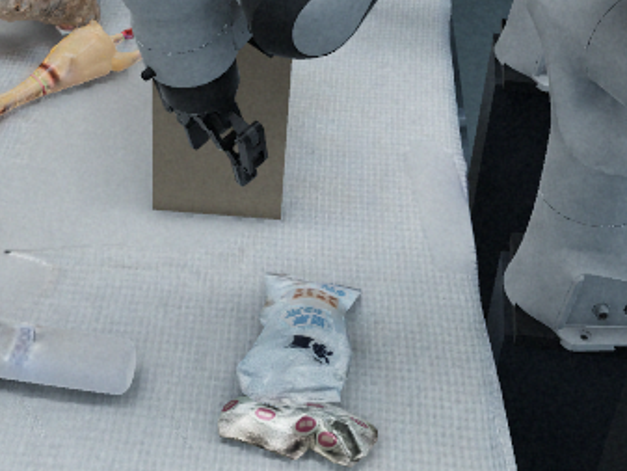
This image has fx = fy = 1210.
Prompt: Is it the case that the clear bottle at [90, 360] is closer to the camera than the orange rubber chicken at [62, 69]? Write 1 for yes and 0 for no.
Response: 1

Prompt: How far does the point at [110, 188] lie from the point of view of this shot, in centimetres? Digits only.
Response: 148

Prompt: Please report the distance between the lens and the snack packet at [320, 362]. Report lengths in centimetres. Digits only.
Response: 124

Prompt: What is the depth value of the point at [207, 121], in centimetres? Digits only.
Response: 113

